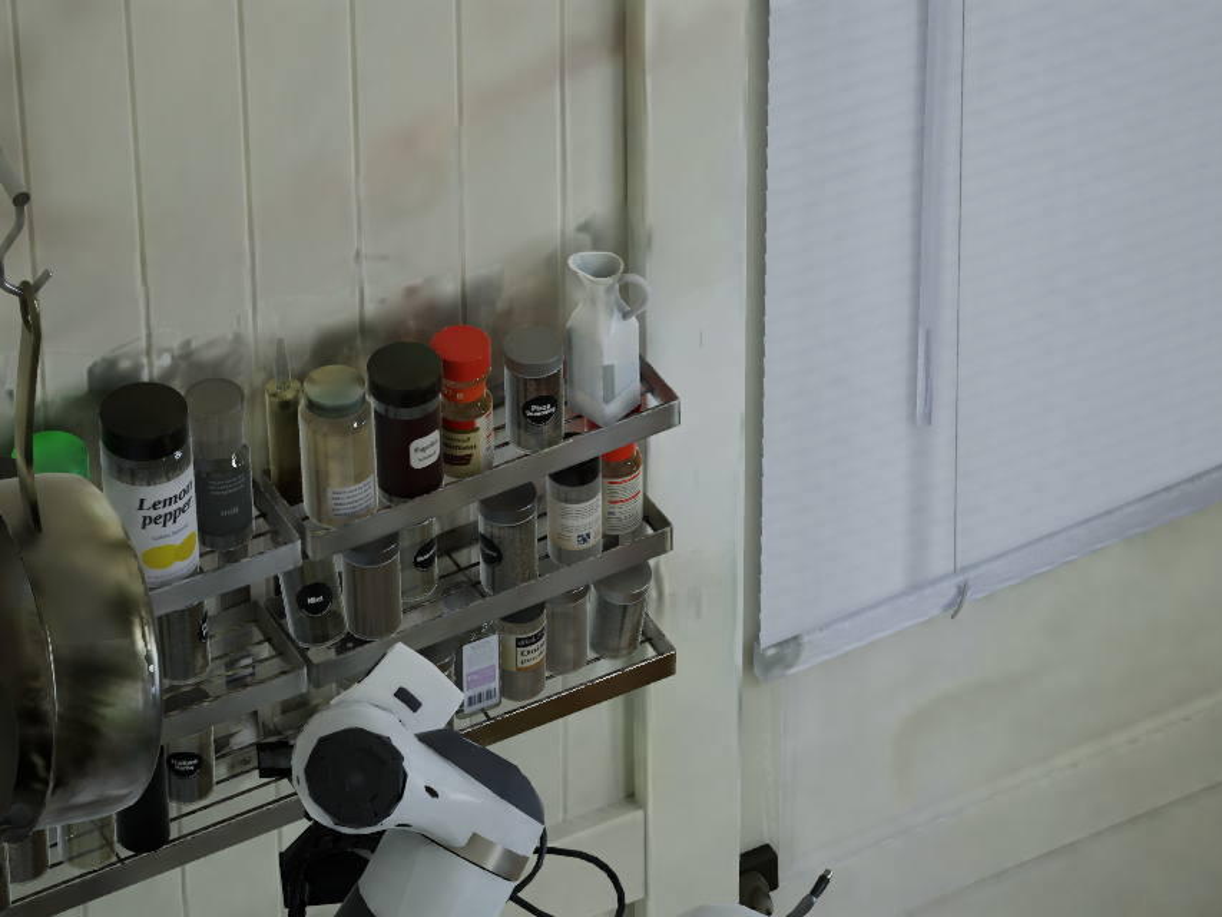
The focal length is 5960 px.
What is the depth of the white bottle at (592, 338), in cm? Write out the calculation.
Real size ~ 5.4 cm
Edge pixels: (565, 338), (638, 340)
Apparent size = sqrt((638 - 565)**2 + (340 - 338)**2) = 73 px
Distance from the camera = focal length * real size / apparent size = 5960 * 5.4 / 73 = 440.9 cm
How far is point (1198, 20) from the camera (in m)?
4.758
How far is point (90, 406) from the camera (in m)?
4.259
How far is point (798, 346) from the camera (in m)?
4.744
